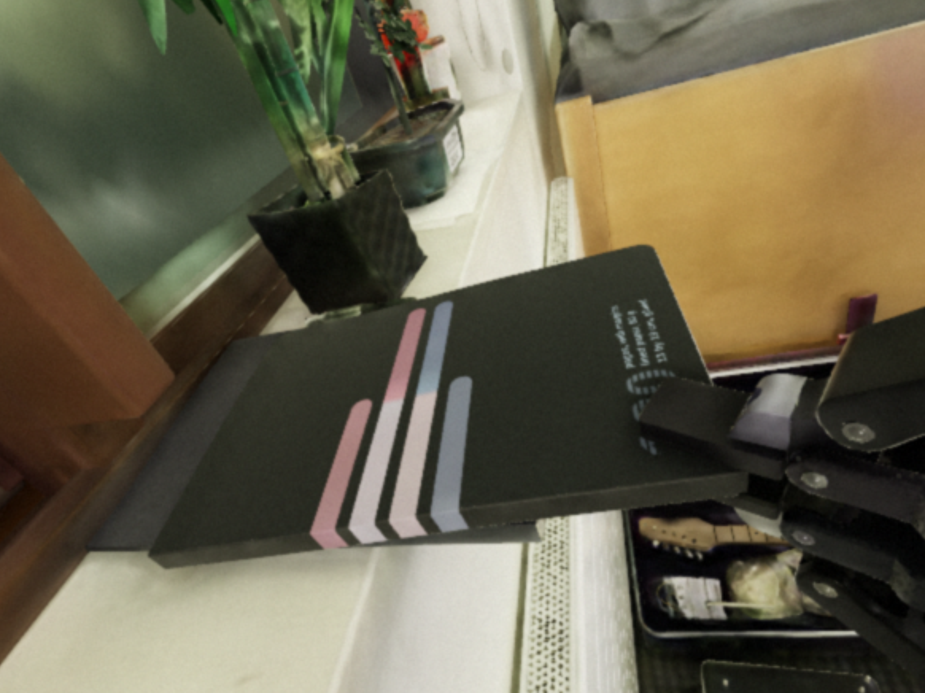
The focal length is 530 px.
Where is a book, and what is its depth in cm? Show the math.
Pixel: (542, 364)
Opposite edges: (217, 431), (705, 367)
Apparent size = √((705 - 217)² + (431 - 367)²) = 492 px
Physical size ≈ 19.3 cm
Distance from the camera = focal length × physical size / apparent size = 530 × 19.3 / 492 = 20.8 cm
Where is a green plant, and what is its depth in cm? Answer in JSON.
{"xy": [429, 166], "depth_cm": 43.4}
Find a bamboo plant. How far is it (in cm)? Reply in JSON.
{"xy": [323, 253], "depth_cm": 31.4}
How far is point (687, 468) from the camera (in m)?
0.14
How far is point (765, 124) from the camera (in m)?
0.90
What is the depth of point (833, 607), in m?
0.14
